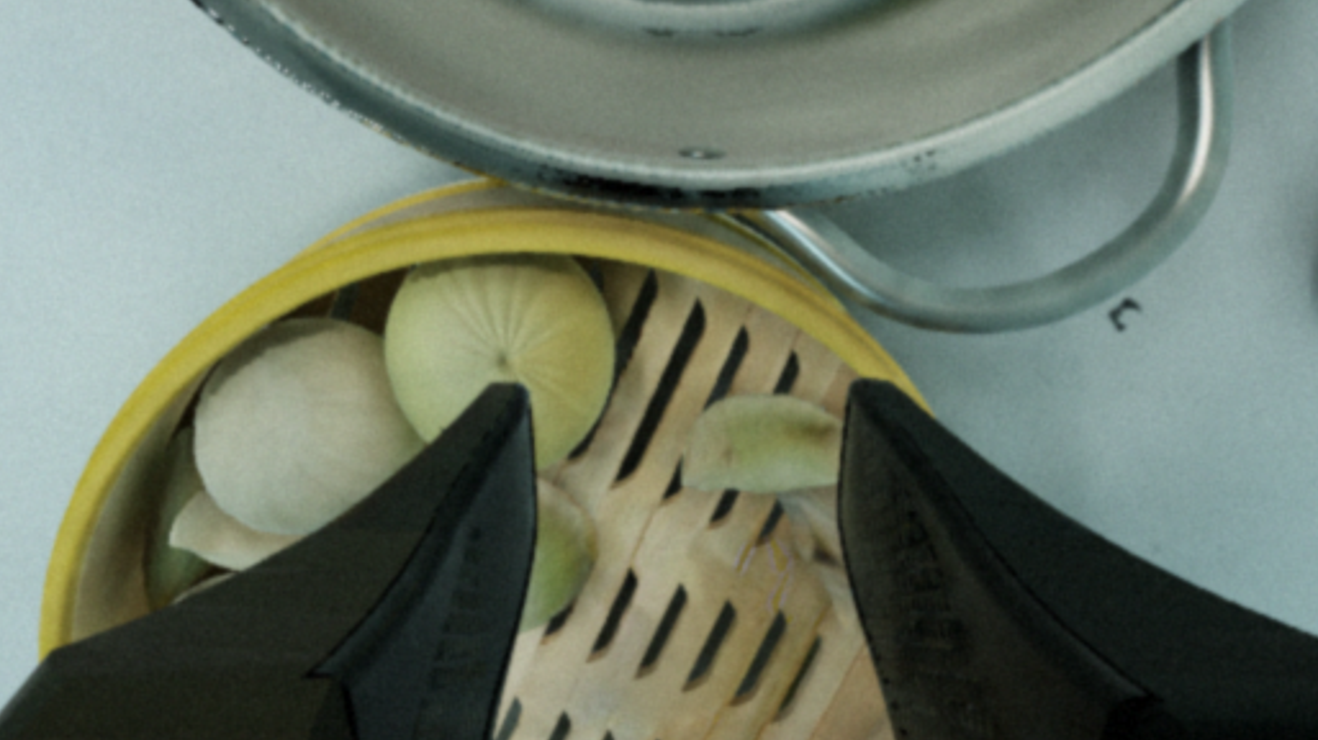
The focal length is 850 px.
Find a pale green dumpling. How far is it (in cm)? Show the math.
Pixel: (782, 443)
Edges: (761, 393), (761, 492)
Apparent size = 492 - 393 = 99 px
Real size ≈ 2.6 cm
Distance = focal length * real size / apparent size = 850 * 2.6 / 99 = 22.3 cm
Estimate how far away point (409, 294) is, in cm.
17.9
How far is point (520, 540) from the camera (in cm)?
11.0
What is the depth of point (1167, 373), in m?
0.257
